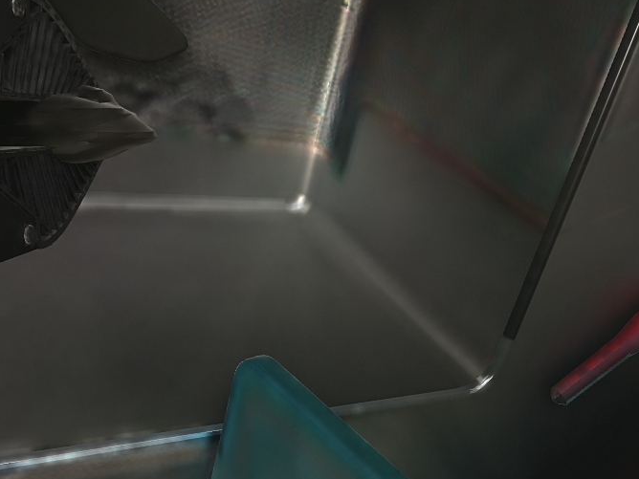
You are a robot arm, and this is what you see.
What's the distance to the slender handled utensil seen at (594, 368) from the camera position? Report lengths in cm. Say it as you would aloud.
thirty-one centimetres

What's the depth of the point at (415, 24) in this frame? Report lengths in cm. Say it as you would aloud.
thirty-three centimetres

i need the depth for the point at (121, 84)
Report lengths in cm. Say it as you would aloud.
thirty-four centimetres

